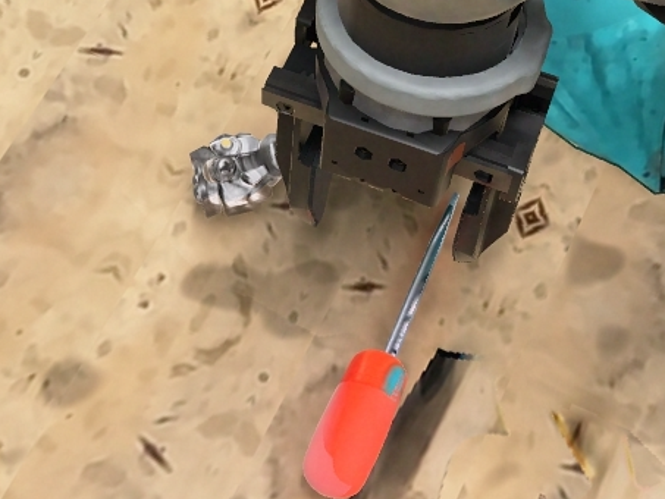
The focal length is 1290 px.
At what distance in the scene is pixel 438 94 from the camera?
333 millimetres

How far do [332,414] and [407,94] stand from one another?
0.147 meters

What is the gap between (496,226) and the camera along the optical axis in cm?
40.9

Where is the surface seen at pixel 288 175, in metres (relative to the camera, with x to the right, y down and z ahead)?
(-0.014, -0.024, 0.424)

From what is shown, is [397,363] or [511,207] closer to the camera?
[511,207]

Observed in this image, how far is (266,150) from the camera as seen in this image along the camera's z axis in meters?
0.480

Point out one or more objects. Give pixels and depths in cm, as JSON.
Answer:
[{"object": "silver carburetor", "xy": [225, 185], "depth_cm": 48.2}, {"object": "orange handled screwdriver", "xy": [379, 391], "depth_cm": 44.5}]

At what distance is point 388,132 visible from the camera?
0.349m

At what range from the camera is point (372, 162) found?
1.184ft

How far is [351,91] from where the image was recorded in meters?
0.348

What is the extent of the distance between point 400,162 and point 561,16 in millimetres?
208

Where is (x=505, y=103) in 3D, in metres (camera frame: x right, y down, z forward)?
(0.048, -0.040, 0.357)

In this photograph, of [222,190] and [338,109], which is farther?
[222,190]

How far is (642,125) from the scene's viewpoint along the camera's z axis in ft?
1.691

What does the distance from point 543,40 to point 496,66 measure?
0.017m

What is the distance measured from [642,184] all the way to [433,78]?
19.6 centimetres

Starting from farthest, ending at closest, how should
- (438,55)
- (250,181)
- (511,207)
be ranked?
(250,181)
(511,207)
(438,55)

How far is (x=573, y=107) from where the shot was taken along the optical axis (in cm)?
51.9
